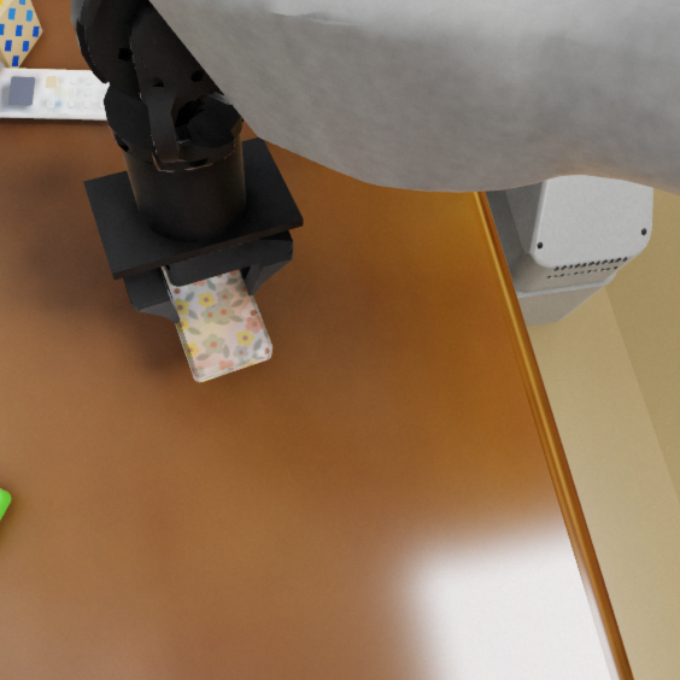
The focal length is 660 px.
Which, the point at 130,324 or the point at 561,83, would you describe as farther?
the point at 130,324

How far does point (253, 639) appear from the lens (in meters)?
0.454

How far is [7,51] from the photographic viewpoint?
55.5cm

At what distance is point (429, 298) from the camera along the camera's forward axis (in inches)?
21.86

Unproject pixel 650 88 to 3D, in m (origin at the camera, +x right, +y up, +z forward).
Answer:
(0.067, 0.054, 0.143)

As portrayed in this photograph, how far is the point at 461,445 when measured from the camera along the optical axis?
0.517m

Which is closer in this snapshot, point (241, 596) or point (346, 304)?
point (241, 596)

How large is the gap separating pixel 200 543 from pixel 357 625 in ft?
0.409

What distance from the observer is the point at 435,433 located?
1.699 ft

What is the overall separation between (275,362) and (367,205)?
16.4 cm

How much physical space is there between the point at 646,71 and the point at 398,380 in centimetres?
39.7

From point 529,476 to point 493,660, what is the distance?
134 mm

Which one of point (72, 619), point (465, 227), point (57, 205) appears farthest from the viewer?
point (465, 227)

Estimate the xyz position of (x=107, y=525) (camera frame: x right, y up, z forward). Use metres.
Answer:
(-0.165, -0.131, 0.466)

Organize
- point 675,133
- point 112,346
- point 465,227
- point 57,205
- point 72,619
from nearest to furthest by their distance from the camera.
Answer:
1. point 675,133
2. point 72,619
3. point 112,346
4. point 57,205
5. point 465,227

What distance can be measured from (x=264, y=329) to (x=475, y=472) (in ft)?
0.672

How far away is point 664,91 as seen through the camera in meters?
0.142

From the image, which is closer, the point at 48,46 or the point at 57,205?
the point at 57,205

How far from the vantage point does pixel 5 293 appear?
511 mm

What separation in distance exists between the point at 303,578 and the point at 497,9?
411mm

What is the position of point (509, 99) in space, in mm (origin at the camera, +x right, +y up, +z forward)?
(42, 59, 163)

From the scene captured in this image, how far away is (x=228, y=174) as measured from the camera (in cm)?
31.2

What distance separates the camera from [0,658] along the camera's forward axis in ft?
1.412
